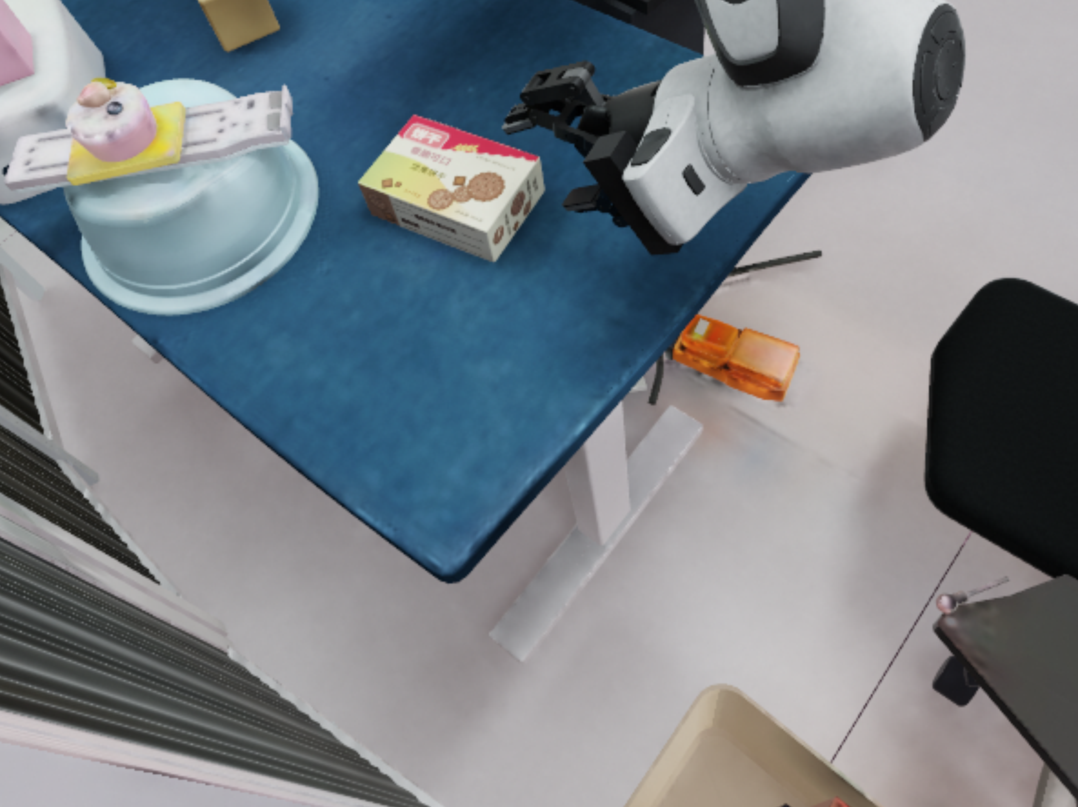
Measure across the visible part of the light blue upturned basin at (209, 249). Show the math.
Actual span ≈ 24.7 cm
Edges: (83, 259), (316, 210)
Apparent span = √((316 - 83)² + (259 - 210)²) = 238 px
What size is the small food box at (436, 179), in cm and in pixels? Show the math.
Actual span ≈ 15.8 cm
Edges: (378, 157), (528, 214)
Apparent span = √((528 - 378)² + (214 - 157)²) = 160 px
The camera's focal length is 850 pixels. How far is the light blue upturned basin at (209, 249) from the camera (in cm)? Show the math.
Depth = focal length · actual span / apparent span = 850 · 24.7 / 238 = 88.2 cm
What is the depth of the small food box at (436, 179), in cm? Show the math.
Depth = focal length · actual span / apparent span = 850 · 15.8 / 160 = 83.9 cm
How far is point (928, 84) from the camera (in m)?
0.46
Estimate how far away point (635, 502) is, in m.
1.41
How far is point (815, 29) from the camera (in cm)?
46.4
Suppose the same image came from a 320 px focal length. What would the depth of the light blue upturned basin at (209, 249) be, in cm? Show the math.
Depth = focal length · actual span / apparent span = 320 · 24.7 / 238 = 33.2 cm
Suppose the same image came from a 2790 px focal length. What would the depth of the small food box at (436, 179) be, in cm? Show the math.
Depth = focal length · actual span / apparent span = 2790 · 15.8 / 160 = 275.5 cm
